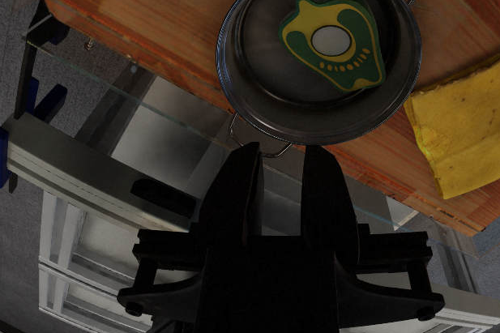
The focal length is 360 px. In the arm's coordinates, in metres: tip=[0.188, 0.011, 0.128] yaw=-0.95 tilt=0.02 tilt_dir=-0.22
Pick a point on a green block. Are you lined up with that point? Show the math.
Green block: at (342, 37)
Where the gripper would land: (285, 80)
Offset right in the picture: about 0.028 m
Offset up in the picture: about 0.036 m
Picture right, in the arm's axes = (cos(yaw), sin(yaw)) = (cos(-0.95), sin(-0.95)) = (0.582, -0.813)
Picture up, in the arm's axes = (-sin(yaw), cos(yaw)) = (0.813, 0.582)
Move = offset right * picture right + offset up * picture up = 0.028 * (0.582, -0.813) + 0.036 * (0.813, 0.582) = (0.046, -0.002) m
Target = tip + move = (0.188, 0.011) + (0.046, -0.002) = (0.234, 0.009) m
Distance to move = sqrt(0.046^2 + (-0.002)^2) = 0.046 m
Lined up (within 0.02 m)? 0.046 >= 0.02, so no
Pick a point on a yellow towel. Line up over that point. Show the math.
Yellow towel: at (486, 138)
Where the gripper would land: (285, 80)
Offset right in the picture: about 0.141 m
Offset up in the picture: about -0.043 m
Picture right, in the arm's axes = (cos(yaw), sin(yaw)) = (cos(-0.95), sin(-0.95)) = (0.582, -0.813)
Picture up, in the arm's axes = (-sin(yaw), cos(yaw)) = (0.813, 0.582)
Move = offset right * picture right + offset up * picture up = 0.141 * (0.582, -0.813) + (-0.043) * (0.813, 0.582) = (0.047, -0.140) m
Target = tip + move = (0.188, 0.011) + (0.047, -0.140) = (0.235, -0.129) m
Distance to move = sqrt(0.047^2 + (-0.140)^2) = 0.148 m
Lined up to begin with (within 0.02 m)? 0.148 >= 0.02, so no
